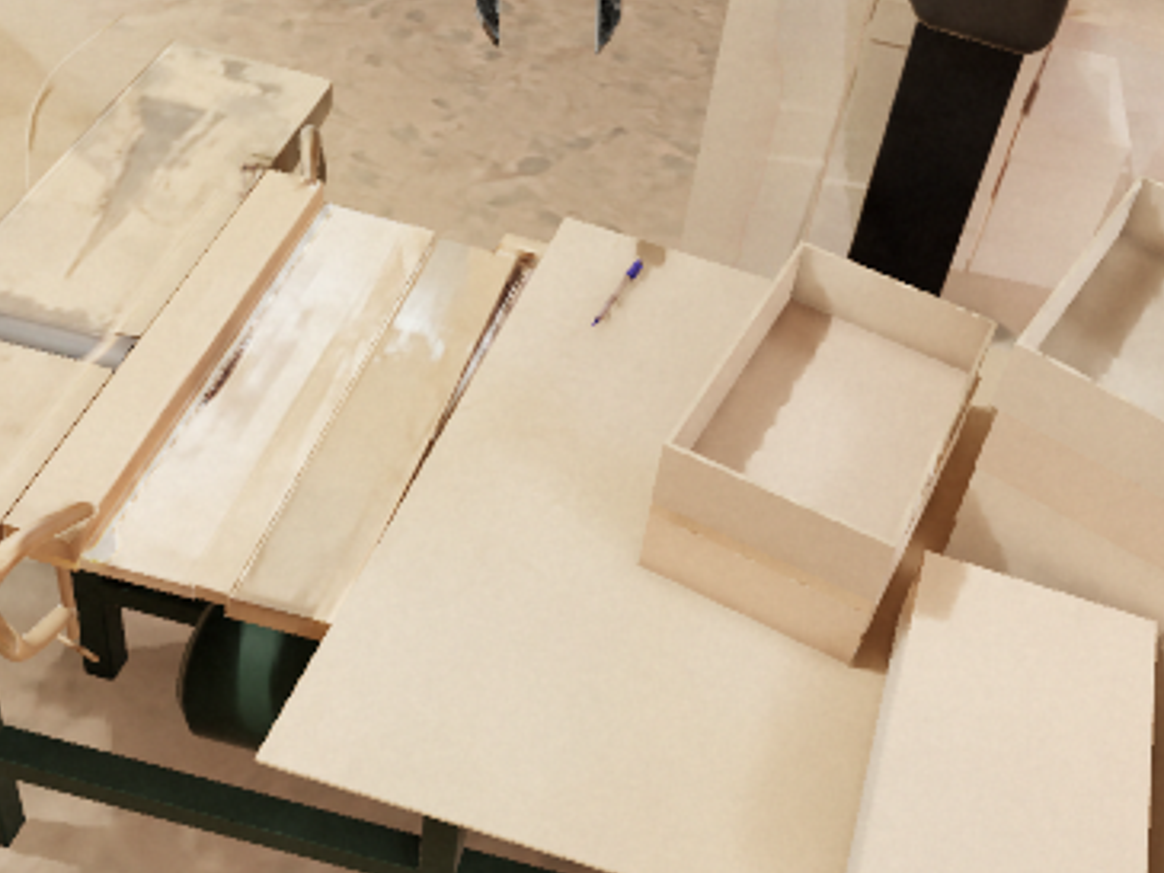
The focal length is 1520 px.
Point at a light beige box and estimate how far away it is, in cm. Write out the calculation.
Position in the image: (829, 362)
Opposite edges: (719, 364), (936, 463)
Size in pixels = sqrt((936 - 719)^2 + (463 - 364)^2) = 239 px
True size ≈ 24.8 cm
Depth = focal length * true size / size in pixels = 1520 * 24.8 / 239 = 157.7 cm
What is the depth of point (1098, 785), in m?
1.31
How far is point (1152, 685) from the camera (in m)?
1.41
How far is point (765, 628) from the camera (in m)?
1.49
